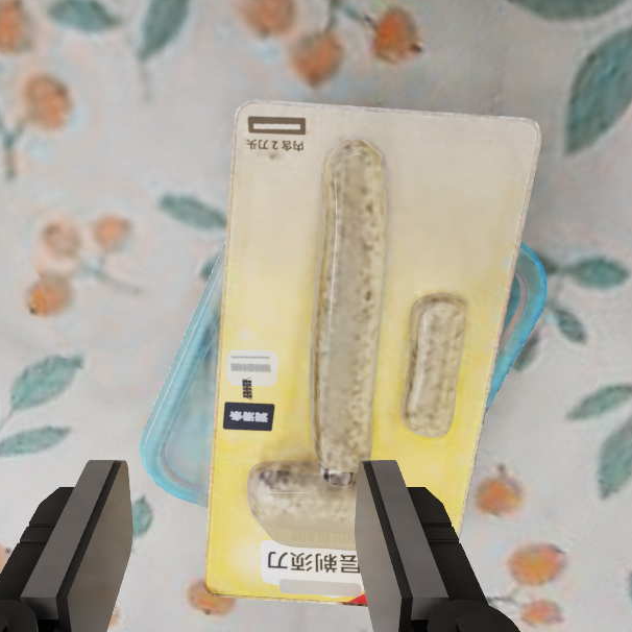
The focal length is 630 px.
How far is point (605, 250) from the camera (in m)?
0.261
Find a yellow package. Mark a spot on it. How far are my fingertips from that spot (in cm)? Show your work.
Where the fingertips would meet: pixel (242, 513), depth ≈ 12.2 cm
Yellow package: pixel (383, 249), depth ≈ 19.7 cm
Forward = object depth − fingertip depth = 19.7 − 12.2 = 7.5 cm
Right of the fingertips ≈ 4.2 cm
Down from the fingertips ≈ -5.8 cm
Distance = √(forward² + right² + down²) = √(7.5² + 4.2² + (-5.8)²) = 10.4 cm
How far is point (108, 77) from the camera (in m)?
0.239
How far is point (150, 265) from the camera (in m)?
0.264
